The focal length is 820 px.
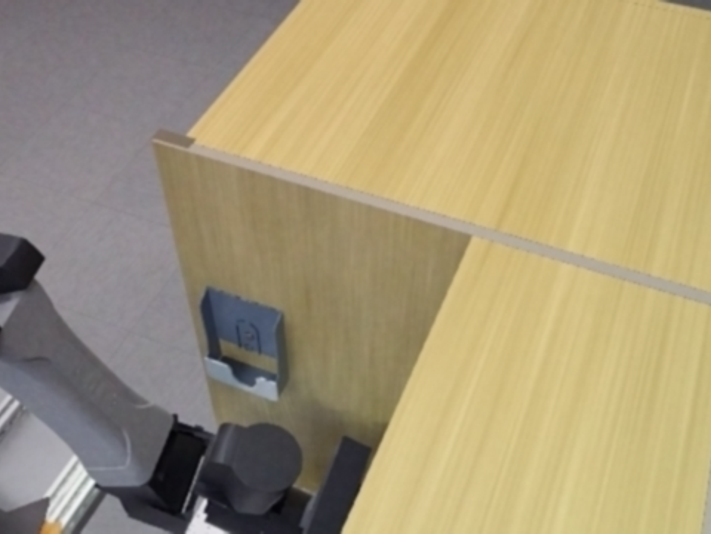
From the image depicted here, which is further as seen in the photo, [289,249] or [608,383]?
[289,249]

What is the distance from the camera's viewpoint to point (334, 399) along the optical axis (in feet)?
2.37

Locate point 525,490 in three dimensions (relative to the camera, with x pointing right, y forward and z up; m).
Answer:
(0.082, 0.398, -0.108)

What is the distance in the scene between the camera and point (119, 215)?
2.00 m

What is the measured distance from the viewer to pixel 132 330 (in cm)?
177.3

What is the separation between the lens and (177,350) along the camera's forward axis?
1.74 m

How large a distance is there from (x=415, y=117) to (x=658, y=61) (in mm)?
202

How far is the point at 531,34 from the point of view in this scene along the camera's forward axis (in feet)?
2.16

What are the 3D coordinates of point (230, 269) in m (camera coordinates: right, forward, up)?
(-0.098, 0.642, -0.002)

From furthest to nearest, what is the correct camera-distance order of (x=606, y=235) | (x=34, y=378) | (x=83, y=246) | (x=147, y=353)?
1. (x=83, y=246)
2. (x=147, y=353)
3. (x=34, y=378)
4. (x=606, y=235)

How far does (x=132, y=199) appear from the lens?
6.698ft

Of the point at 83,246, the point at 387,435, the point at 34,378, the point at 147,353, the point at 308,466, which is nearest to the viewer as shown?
the point at 387,435

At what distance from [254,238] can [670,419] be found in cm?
31.1

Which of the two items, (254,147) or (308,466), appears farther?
(308,466)

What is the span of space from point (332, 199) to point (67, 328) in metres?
0.22

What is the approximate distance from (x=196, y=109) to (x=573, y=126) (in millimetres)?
1835

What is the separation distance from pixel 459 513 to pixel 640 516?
0.279 ft

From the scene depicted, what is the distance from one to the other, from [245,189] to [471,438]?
0.24 m

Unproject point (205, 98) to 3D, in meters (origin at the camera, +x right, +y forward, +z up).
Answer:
(-0.426, 2.314, 0.476)

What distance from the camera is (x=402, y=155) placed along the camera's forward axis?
1.838ft

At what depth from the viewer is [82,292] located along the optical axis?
184.1cm

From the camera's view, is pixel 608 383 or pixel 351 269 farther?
pixel 351 269

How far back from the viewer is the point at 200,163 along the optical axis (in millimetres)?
565
